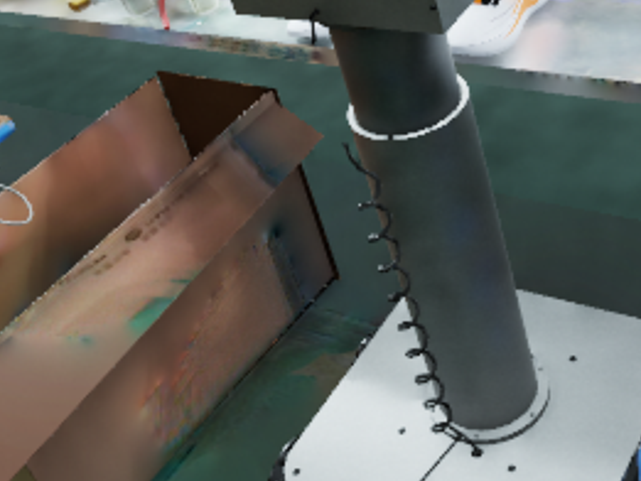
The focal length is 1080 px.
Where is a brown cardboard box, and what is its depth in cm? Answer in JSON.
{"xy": [192, 261], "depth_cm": 193.5}
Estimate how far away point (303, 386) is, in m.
2.183
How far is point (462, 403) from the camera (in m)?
1.572
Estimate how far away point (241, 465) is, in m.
2.055
